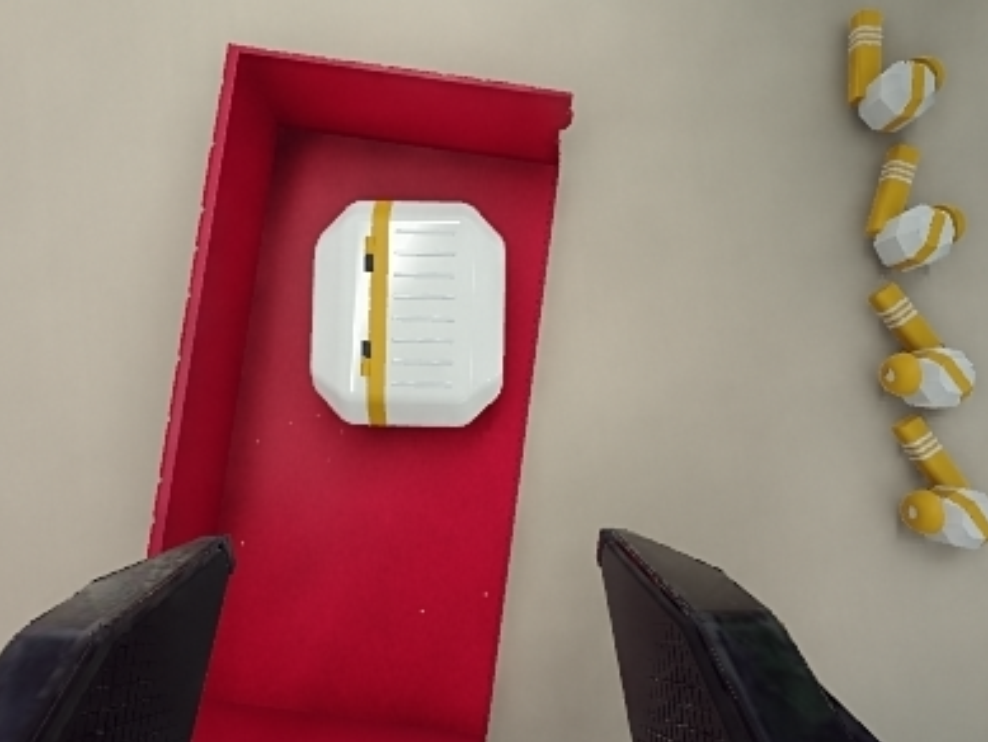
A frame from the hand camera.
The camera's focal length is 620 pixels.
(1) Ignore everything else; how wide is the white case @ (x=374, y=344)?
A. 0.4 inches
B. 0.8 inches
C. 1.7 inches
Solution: C
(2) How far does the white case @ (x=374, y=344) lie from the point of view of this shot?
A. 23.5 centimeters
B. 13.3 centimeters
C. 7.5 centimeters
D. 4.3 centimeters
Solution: B
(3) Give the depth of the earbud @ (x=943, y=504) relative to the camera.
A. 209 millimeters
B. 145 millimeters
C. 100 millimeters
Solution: B
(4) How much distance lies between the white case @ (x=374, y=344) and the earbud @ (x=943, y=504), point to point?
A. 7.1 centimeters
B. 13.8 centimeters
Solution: B
